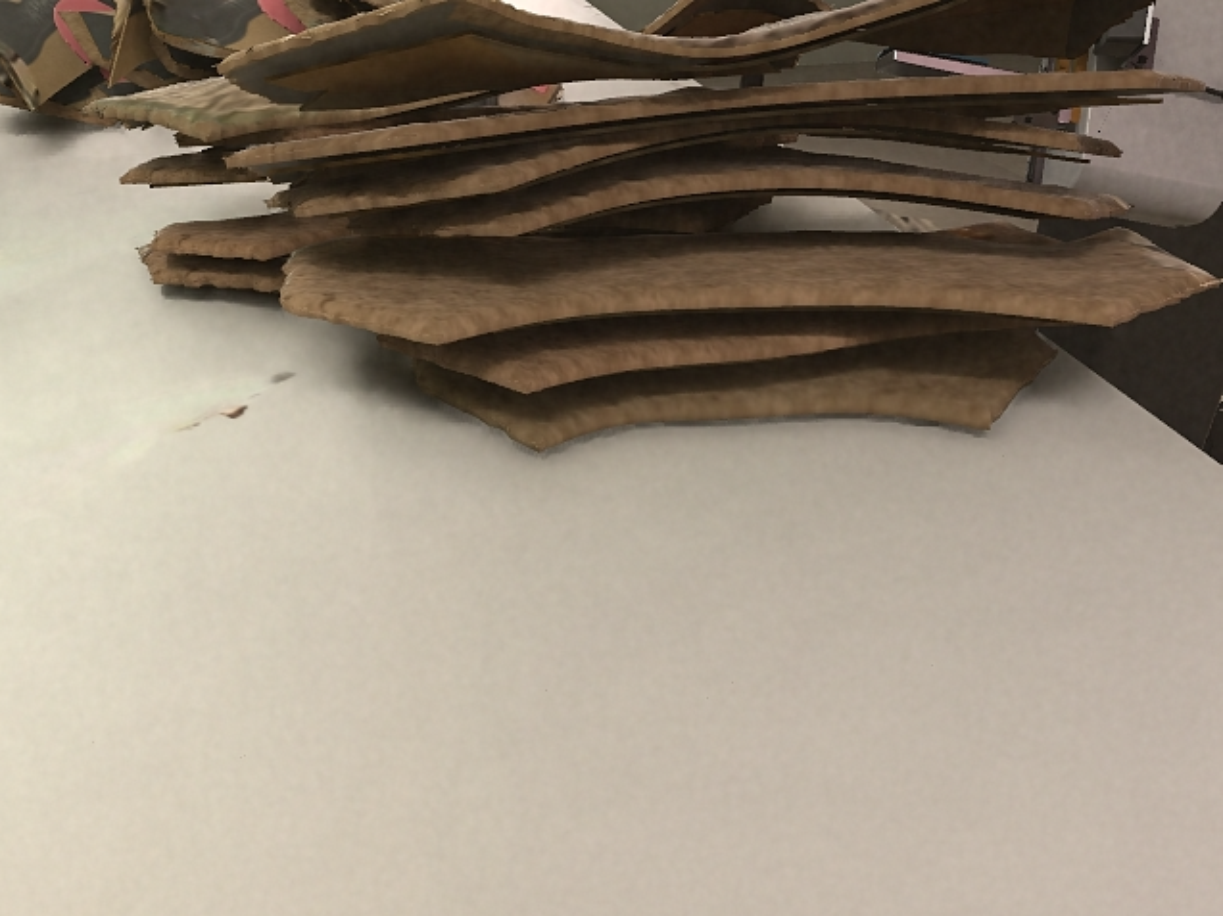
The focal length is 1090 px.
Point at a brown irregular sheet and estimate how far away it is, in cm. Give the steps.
Position in the image: (415, 139)
Edge pixels: (226, 165), (1175, 73)
Apparent span = sqrt((1175 - 226)^2 + (165 - 73)^2) = 953 px
True span ≈ 31.9 cm
Depth = focal length * true span / apparent span = 1090 * 31.9 / 953 = 36.5 cm
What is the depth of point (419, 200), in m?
0.369
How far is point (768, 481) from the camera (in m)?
0.390
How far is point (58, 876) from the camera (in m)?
0.253
